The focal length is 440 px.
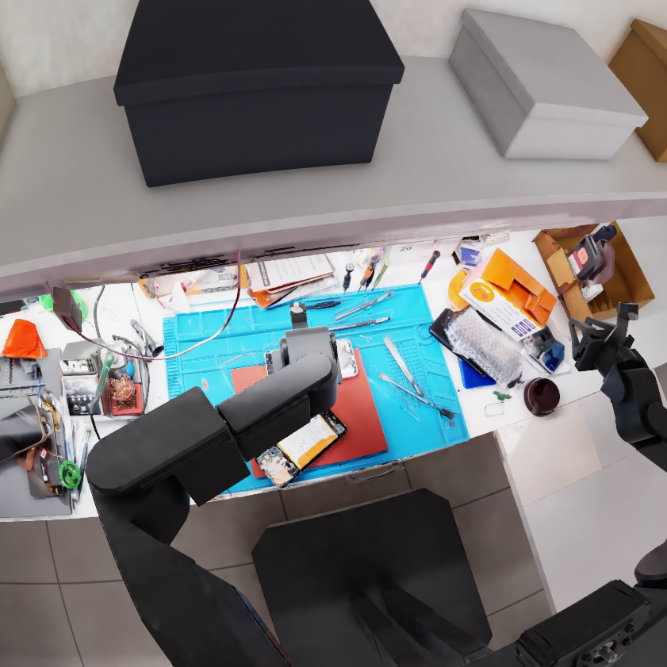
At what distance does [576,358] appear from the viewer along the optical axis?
67.1cm

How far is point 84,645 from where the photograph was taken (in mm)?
1158

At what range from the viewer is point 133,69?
0.30 meters

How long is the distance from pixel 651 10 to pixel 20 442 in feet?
4.46

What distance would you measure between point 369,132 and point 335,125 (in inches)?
1.50

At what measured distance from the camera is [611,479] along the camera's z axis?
0.80 meters

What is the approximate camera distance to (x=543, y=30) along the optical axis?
47.3cm

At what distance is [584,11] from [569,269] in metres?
0.58

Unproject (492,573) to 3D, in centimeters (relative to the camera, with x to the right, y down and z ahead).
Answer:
(54.8, 90.2, 140.6)

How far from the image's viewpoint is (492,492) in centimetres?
152.4

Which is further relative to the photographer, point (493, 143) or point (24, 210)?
point (493, 143)

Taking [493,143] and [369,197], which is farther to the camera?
[493,143]

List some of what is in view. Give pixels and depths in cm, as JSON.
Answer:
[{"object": "storage box", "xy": [238, 92], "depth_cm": 32.8}]

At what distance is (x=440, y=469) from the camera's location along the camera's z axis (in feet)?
5.07

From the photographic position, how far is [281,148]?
15.88 inches

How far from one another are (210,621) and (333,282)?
685mm

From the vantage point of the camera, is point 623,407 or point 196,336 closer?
point 623,407

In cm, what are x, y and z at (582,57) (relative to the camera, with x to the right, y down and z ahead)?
(33.6, -38.2, 45.9)
